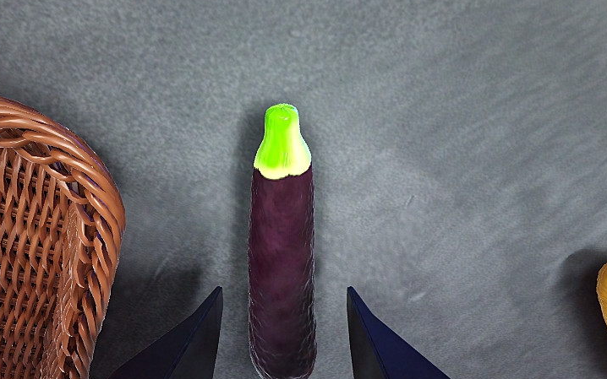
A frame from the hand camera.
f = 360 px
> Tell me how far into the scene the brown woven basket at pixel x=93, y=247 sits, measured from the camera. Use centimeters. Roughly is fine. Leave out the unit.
14
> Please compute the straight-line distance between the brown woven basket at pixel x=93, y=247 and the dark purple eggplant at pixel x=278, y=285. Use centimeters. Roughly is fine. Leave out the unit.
8
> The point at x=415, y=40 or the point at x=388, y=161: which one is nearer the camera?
point at x=415, y=40
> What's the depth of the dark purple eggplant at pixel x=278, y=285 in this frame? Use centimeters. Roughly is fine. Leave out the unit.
18
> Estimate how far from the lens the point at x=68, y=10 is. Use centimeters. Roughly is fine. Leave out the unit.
15
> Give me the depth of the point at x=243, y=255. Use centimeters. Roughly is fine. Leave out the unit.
21
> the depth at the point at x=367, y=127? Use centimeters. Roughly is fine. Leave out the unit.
18
